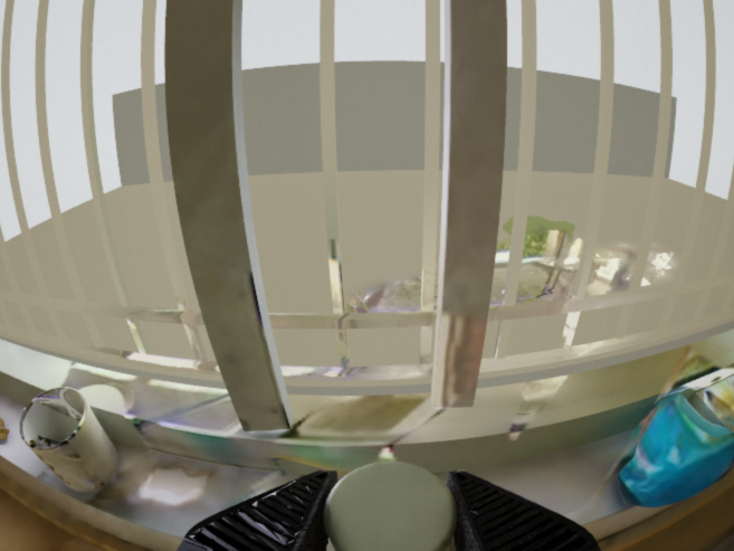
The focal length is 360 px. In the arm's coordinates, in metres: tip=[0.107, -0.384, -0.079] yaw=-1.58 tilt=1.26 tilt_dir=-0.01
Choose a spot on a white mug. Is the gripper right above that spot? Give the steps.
White mug: at (78, 454)
Spot straight below the gripper: (392, 495)
Gap right in the image ≈ -0.309 m
Gap up in the image ≈ 0.045 m
Image right, in the arm's axes = (cos(yaw), sin(yaw)) = (cos(-1.58), sin(-1.58)) = (-0.009, -1.000)
Image up, in the arm's axes = (-sin(yaw), cos(yaw)) = (1.000, -0.009)
Move = gap right × image right + gap up × image up = -0.309 × (-0.009, -1.000) + 0.045 × (1.000, -0.009) = (0.048, 0.309) m
Target = tip + move = (0.107, -0.384) + (0.048, 0.309) = (0.155, -0.075) m
Distance to move = √(0.048² + 0.309²) = 0.313 m
Lined up (within 0.02 m)? 0.313 ≥ 0.02, so no
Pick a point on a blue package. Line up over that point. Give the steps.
Blue package: at (665, 442)
Spot straight below the gripper: (392, 495)
Gap right in the image ≈ 0.258 m
Gap up in the image ≈ 0.085 m
Image right, in the arm's axes = (cos(yaw), sin(yaw)) = (cos(-1.58), sin(-1.58)) = (-0.009, -1.000)
Image up, in the arm's axes = (-sin(yaw), cos(yaw)) = (1.000, -0.009)
Move = gap right × image right + gap up × image up = 0.258 × (-0.009, -1.000) + 0.085 × (1.000, -0.009) = (0.083, -0.259) m
Target = tip + move = (0.107, -0.384) + (0.083, -0.259) = (0.190, -0.643) m
Distance to move = √(0.083² + (-0.259)²) = 0.272 m
Lined up before the move (within 0.02 m)? 0.272 ≥ 0.02, so no
